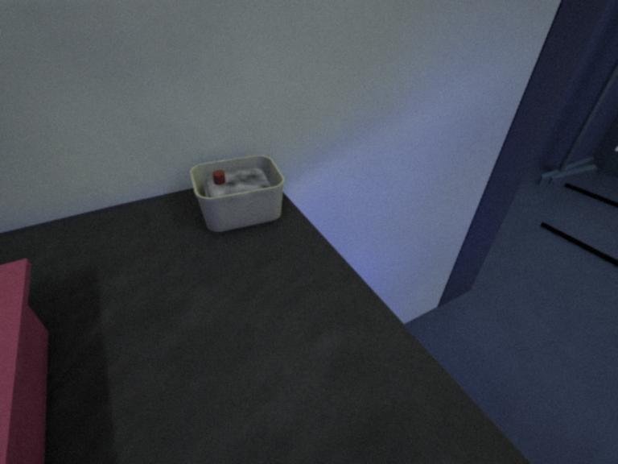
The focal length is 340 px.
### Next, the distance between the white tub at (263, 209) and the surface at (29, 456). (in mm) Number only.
305

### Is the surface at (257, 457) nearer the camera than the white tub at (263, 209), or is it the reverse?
surface at (257, 457)

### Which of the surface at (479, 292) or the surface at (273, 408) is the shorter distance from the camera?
surface at (273, 408)

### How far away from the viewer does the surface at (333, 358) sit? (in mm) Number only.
309

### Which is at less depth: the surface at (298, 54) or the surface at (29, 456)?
surface at (29, 456)

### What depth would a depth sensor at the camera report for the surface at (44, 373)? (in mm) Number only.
287

